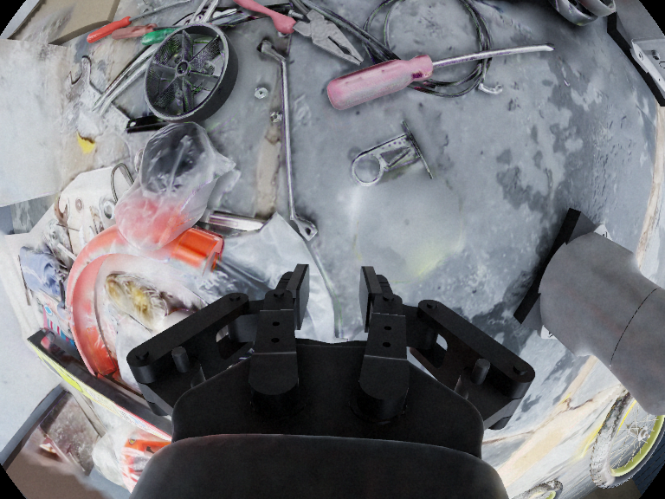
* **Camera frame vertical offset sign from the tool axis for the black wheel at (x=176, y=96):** up
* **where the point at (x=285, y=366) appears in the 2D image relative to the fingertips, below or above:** below
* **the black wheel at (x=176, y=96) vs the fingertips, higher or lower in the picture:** higher
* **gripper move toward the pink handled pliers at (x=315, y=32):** 21 mm left, 207 mm up, 127 mm forward
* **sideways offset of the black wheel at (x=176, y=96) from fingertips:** 171 mm left
